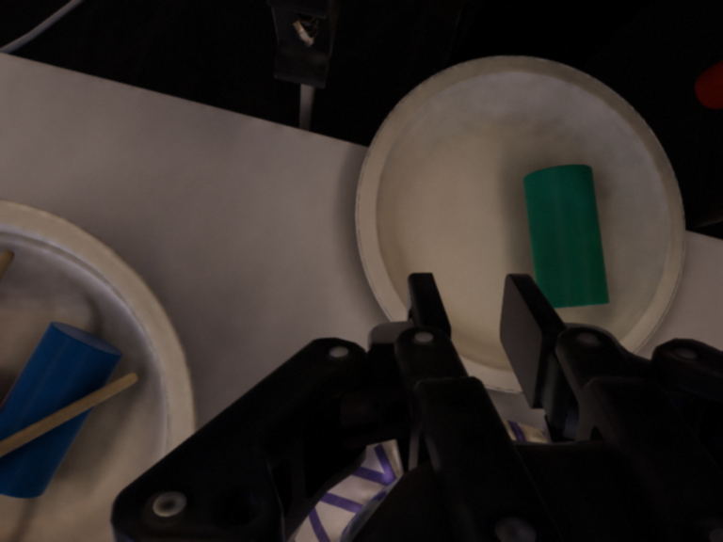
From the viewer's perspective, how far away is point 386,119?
0.253m

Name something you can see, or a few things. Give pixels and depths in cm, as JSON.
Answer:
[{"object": "green block", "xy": [580, 244], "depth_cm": 24.0}]

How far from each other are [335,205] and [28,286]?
0.431ft

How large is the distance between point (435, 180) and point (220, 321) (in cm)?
11.5

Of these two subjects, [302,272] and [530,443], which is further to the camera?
[302,272]

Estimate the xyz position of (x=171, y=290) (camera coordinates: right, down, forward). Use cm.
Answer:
(-8.2, 0.8, 25.3)

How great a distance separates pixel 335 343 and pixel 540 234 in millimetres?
154

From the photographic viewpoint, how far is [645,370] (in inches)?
4.87

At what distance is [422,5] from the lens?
1087 millimetres

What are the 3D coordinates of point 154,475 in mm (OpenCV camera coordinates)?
(-30, 30, 85)

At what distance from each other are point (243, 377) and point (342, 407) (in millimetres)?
145

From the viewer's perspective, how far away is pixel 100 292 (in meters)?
0.224

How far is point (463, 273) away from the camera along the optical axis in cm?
26.4

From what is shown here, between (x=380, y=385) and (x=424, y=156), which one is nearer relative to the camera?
(x=380, y=385)

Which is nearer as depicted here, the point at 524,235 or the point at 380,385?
the point at 380,385

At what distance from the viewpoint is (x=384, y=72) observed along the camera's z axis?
1.065 m

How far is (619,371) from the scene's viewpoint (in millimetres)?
112

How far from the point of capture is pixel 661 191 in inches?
10.40
